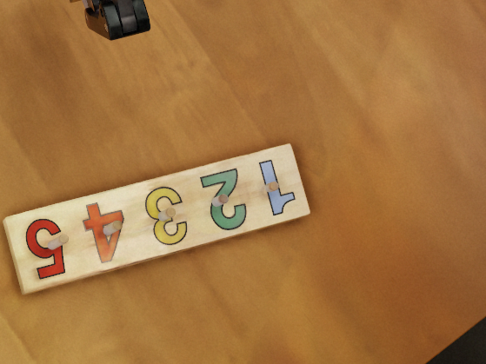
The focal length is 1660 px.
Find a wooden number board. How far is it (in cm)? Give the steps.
Pixel: (73, 226)
Opposite edges: (12, 256), (300, 178)
Size in the image = √((300 - 12)² + (256 - 178)²) = 298 px
Physical size ≈ 21.7 cm
Distance = focal length × physical size / size in the image = 1660 × 21.7 / 298 = 120.9 cm
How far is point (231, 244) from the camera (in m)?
1.194
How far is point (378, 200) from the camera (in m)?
1.225
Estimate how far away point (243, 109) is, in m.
1.213
